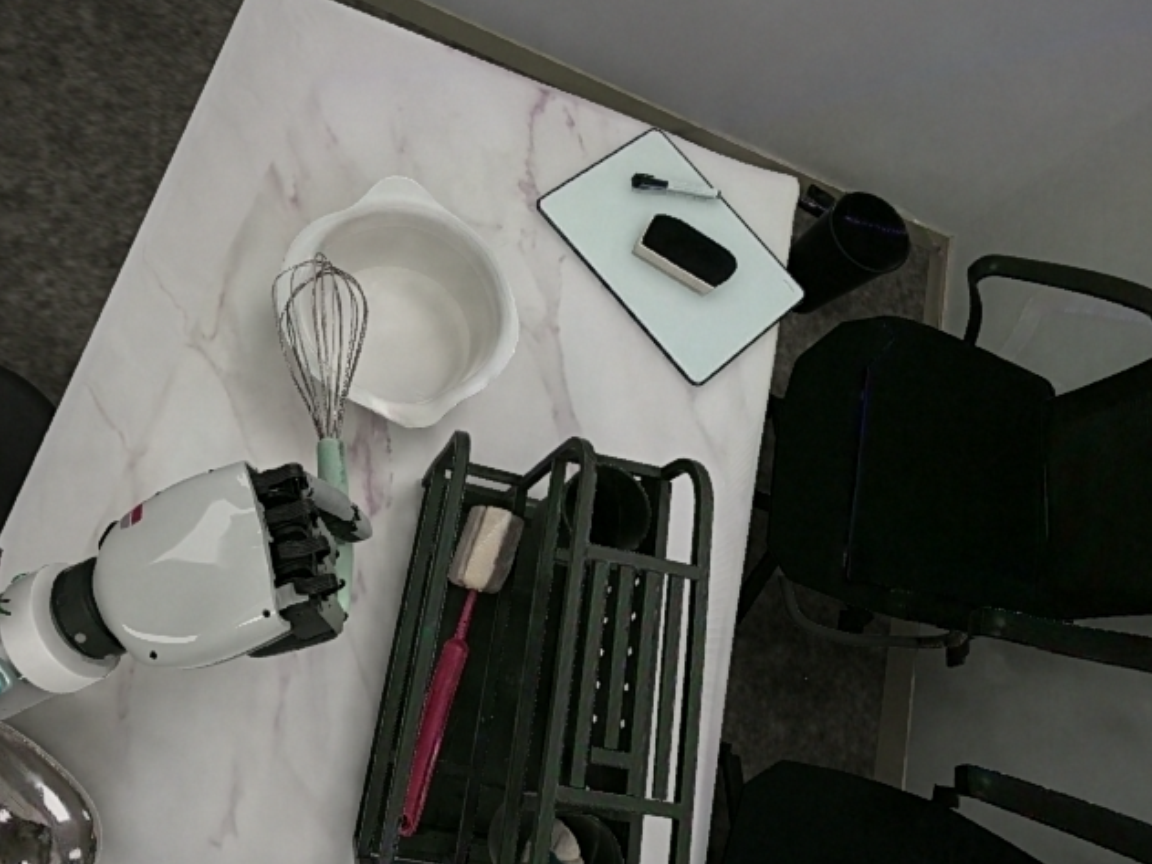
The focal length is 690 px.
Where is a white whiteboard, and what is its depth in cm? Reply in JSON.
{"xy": [756, 289], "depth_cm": 85.4}
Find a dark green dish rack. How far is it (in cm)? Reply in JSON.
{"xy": [501, 738], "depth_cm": 64.8}
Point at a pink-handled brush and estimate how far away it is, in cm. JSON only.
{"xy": [479, 545], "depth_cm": 57.2}
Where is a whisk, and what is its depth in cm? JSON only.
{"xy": [335, 470], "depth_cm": 45.1}
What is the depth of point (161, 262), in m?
0.701
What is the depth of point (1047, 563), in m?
1.174
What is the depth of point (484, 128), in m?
0.829
